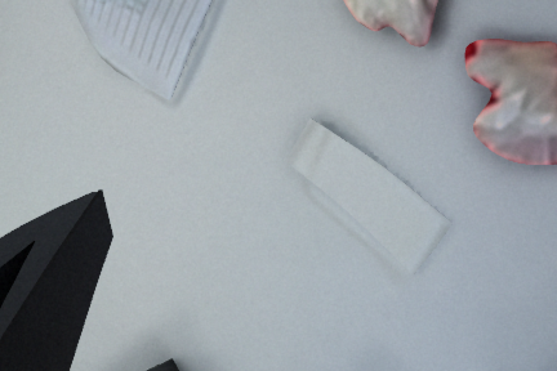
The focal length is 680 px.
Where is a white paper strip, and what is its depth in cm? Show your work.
Pixel: (405, 217)
Edge pixels: (299, 136), (433, 249)
Size in the image = √((433 - 299)² + (249 - 136)²) = 175 px
Actual size ≈ 7.2 cm
Depth = focal length × actual size / size in the image = 680 × 7.2 / 175 = 28.0 cm
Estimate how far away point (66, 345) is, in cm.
10.7
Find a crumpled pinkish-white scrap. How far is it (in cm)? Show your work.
Pixel: (551, 132)
Edge pixels: (533, 41), (533, 164)
Size in the image = 164 - 41 = 123 px
Actual size ≈ 4.1 cm
Depth = focal length × actual size / size in the image = 680 × 4.1 / 123 = 22.7 cm
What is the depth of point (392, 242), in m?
0.270
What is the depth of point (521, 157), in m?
0.232
